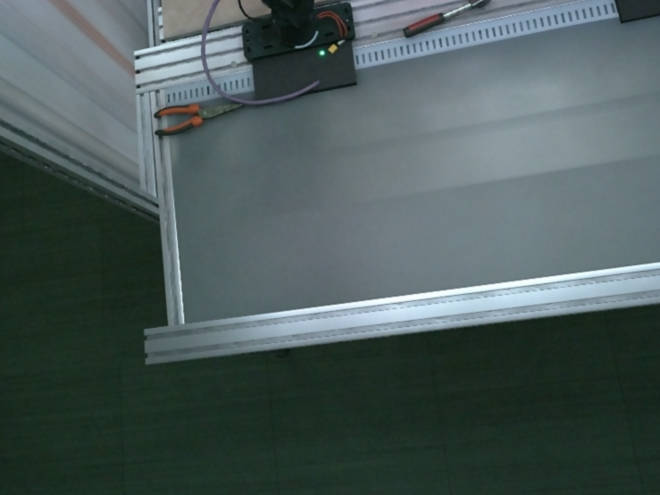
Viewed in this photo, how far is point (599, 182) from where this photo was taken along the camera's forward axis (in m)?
0.821

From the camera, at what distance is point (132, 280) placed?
5.896 ft

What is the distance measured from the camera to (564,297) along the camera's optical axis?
0.798 metres

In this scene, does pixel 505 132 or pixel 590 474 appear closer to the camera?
pixel 505 132

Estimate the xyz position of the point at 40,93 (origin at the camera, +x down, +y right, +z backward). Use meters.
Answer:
(-0.210, -0.394, -0.727)

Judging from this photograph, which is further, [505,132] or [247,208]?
[247,208]

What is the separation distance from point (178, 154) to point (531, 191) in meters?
0.606

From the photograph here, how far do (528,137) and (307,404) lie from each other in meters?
1.074

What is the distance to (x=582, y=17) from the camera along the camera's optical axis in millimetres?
875

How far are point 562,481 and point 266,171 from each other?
1.193 metres

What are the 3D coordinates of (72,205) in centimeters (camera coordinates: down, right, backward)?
(-14.7, -91.2, -189.2)

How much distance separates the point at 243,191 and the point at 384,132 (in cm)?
26.1

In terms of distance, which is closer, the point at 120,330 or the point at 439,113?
the point at 439,113

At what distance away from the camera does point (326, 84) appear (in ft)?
3.024

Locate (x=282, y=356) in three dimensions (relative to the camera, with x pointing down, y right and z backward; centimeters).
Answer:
(33.8, -14.6, -164.8)

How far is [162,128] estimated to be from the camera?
3.235 feet

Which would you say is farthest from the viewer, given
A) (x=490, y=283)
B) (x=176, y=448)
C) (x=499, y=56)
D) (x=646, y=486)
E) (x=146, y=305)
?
(x=146, y=305)

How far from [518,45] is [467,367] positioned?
961 millimetres

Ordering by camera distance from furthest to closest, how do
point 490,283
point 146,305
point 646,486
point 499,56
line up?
point 146,305
point 646,486
point 499,56
point 490,283

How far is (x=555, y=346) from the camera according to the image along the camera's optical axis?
152.2 cm

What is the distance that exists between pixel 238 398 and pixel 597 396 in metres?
1.044

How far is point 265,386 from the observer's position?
1650 mm

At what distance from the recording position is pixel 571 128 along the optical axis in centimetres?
84.4
